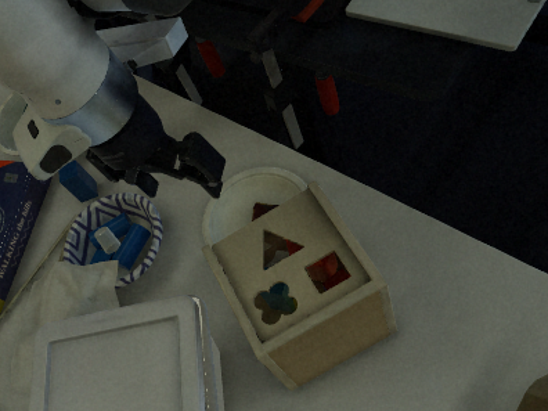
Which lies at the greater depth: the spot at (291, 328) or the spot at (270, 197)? spot at (270, 197)
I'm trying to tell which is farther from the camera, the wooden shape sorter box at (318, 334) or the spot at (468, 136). spot at (468, 136)
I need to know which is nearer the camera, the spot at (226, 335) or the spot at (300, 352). spot at (300, 352)
